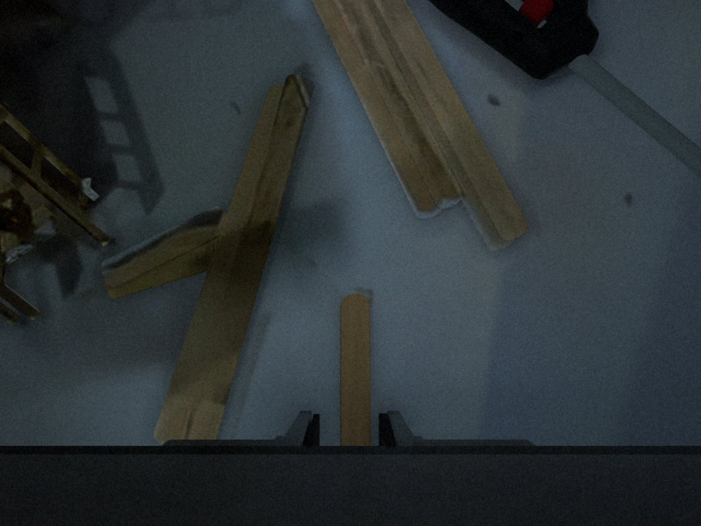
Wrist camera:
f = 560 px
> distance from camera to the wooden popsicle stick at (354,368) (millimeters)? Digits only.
201
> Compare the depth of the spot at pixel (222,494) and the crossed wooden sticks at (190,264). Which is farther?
crossed wooden sticks at (190,264)
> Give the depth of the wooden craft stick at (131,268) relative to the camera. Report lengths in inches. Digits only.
8.1
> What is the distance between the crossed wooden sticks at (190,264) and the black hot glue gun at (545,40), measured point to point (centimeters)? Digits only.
15.1
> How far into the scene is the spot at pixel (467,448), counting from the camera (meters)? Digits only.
0.105
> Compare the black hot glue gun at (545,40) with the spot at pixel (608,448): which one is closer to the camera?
spot at pixel (608,448)
